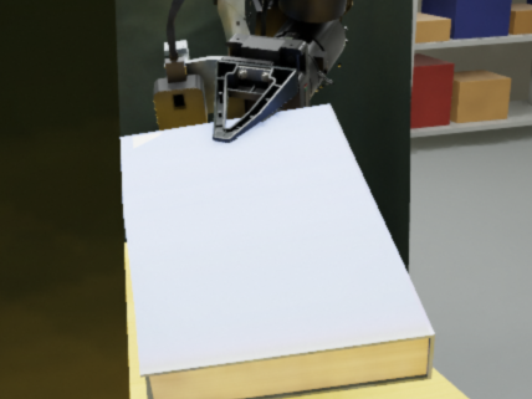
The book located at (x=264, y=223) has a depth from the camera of 56 centimeters.
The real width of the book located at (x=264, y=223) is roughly 16 centimeters.
